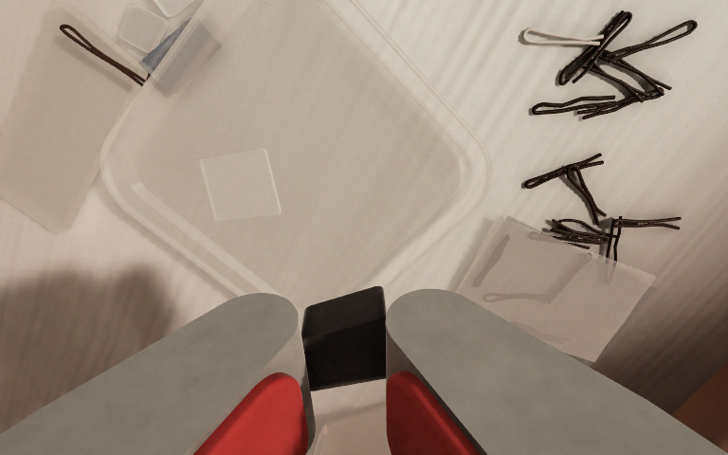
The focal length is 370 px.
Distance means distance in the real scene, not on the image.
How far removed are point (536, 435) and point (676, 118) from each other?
0.641ft

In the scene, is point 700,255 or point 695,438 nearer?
point 695,438

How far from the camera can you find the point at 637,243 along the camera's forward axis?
200 millimetres

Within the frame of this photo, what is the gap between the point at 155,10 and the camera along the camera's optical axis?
15.9 centimetres

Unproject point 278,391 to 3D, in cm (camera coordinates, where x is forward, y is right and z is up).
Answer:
(6.3, -1.5, -2.8)

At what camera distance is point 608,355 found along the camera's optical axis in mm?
227

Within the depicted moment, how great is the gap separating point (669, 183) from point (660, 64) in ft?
0.193

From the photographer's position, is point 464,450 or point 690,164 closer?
point 464,450

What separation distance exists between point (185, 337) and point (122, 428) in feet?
0.057

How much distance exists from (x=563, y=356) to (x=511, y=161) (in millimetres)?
139

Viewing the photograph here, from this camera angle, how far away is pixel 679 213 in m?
0.194

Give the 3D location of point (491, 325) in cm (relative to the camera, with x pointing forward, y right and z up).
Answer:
(6.9, 2.4, -1.8)

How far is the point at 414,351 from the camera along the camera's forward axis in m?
0.064

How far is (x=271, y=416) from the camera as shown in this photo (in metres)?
0.063

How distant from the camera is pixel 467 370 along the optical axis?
0.060 metres

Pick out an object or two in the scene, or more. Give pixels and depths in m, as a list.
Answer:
- translucent square [247,193]: 0.181 m
- white wire pin [583,41]: 0.162 m
- translucent small block [140,32]: 0.158 m
- dark wire pin [612,28]: 0.160 m

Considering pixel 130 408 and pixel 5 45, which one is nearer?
pixel 130 408

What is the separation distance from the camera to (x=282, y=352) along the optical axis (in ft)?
0.217
